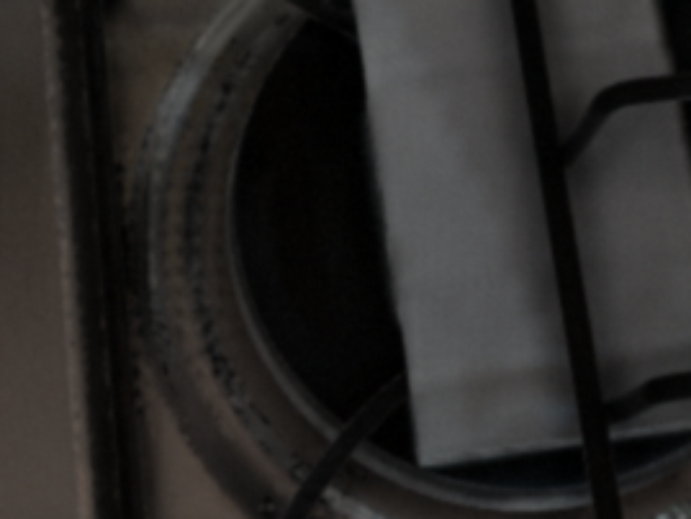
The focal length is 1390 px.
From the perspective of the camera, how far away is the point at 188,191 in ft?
1.051

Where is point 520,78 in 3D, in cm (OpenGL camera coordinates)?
(3.5, 3.6, -27.6)

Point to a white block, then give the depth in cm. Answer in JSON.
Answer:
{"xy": [494, 229], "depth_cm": 27.0}

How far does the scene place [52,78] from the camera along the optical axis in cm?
32.6

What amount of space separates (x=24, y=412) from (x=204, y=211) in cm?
5.9

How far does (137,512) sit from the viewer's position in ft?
0.996

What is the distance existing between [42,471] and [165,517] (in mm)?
29

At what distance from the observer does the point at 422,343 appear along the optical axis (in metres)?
0.265

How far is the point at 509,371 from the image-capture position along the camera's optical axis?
264 millimetres

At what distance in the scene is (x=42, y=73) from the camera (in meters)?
0.326

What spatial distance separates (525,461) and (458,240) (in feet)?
0.153

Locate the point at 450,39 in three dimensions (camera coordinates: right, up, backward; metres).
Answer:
(0.021, 0.044, -0.279)

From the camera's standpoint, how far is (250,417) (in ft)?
1.009

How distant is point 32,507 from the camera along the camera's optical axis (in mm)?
304

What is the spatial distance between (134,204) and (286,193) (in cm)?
4.9
